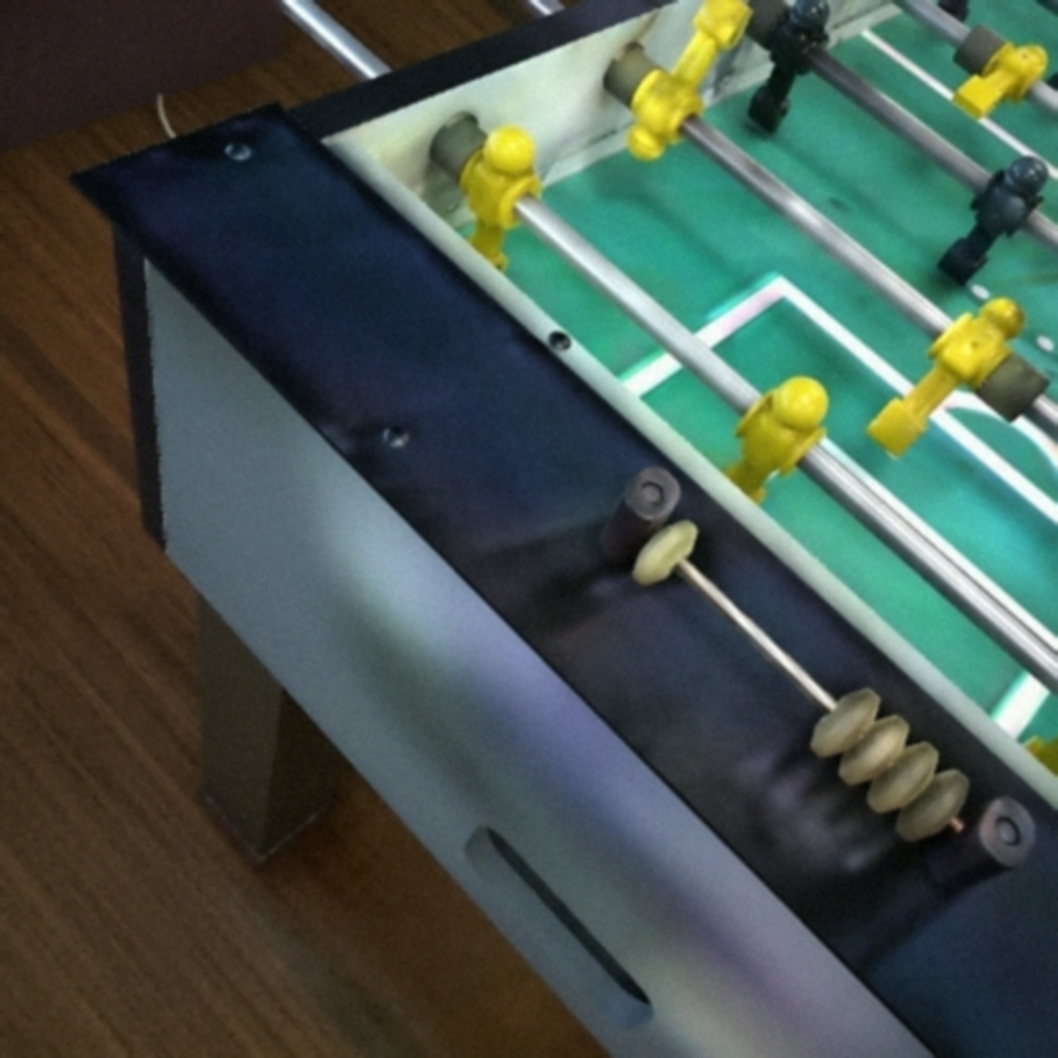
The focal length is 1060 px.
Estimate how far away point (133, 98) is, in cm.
172.8
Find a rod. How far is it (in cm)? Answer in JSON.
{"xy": [1028, 71], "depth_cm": 77.8}
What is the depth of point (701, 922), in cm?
44.2
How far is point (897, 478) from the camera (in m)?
0.646
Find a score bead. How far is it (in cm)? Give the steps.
Position in the image: (842, 728)
Opposite edges: (816, 753), (874, 694)
Size in pixels = √((874 - 816)² + (753 - 694)²) = 83 px
Real size ≈ 2.9 cm
Distance from the camera = focal length · real size / size in pixels = 1060 · 2.9 / 83 = 37.0 cm
